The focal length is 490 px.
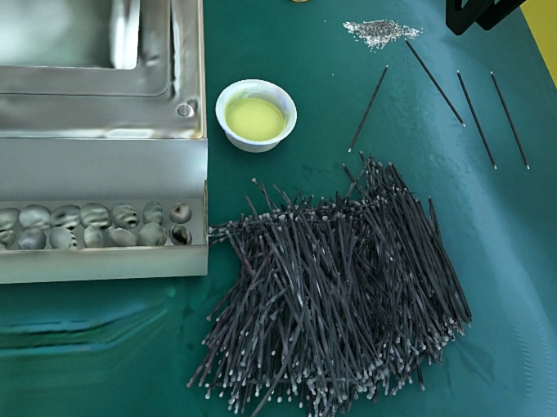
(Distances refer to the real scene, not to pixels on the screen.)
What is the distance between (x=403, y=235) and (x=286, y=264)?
94mm

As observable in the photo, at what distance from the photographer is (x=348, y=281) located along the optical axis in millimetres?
279

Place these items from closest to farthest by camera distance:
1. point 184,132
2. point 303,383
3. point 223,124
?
point 184,132 → point 303,383 → point 223,124

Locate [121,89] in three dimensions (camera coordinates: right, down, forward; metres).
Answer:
(-0.073, -0.055, 0.227)

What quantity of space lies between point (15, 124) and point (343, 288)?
0.600 feet

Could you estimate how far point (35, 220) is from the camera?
0.821ft

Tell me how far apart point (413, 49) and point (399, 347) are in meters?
0.26

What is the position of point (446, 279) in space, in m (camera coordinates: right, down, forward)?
(0.109, 0.046, 0.317)

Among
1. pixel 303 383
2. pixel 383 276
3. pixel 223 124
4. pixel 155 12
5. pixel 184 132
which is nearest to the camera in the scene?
pixel 184 132

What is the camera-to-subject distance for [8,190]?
0.815 feet

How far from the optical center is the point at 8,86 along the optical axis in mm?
219

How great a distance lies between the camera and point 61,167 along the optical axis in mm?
233

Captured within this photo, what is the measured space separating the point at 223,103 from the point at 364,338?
0.591 ft

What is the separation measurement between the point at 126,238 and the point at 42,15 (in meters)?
0.12

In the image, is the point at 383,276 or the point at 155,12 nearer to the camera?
the point at 155,12

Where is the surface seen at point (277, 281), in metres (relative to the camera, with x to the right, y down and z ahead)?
(0.000, 0.042, 0.279)

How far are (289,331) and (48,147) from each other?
6.00 inches

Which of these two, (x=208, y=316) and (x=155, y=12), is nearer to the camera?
(x=155, y=12)

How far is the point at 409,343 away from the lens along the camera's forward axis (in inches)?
11.02

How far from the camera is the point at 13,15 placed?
0.25 m

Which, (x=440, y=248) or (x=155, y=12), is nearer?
(x=155, y=12)

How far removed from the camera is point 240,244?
29.7 cm

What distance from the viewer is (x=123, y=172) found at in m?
0.24
